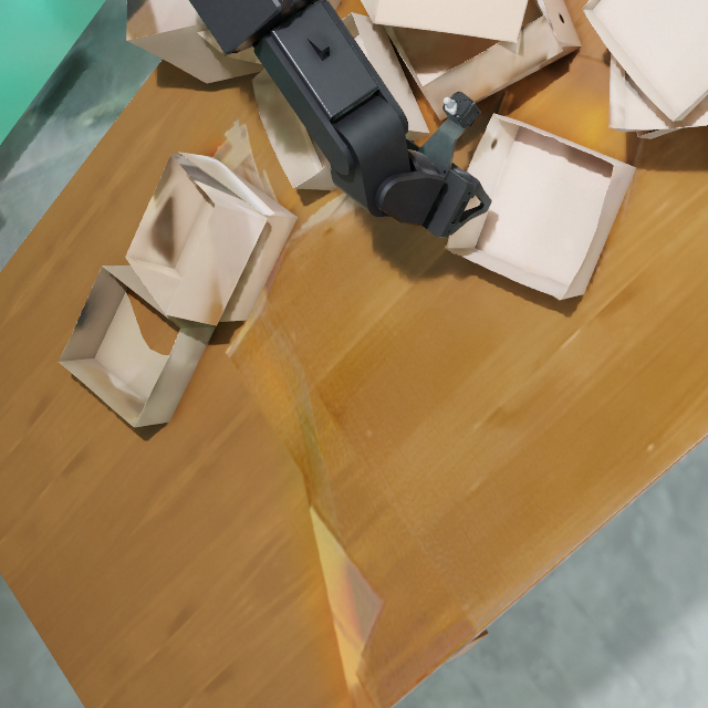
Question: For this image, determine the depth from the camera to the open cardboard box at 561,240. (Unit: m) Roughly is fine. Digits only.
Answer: 1.6

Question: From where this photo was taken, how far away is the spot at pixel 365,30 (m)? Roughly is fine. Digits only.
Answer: 1.6

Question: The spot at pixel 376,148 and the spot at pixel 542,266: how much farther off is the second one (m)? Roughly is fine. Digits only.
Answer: 0.2

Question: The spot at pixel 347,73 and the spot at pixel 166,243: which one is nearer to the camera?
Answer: spot at pixel 347,73

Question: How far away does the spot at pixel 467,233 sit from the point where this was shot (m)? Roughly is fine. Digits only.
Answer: 1.6

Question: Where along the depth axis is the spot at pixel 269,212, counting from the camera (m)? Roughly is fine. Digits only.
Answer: 1.7

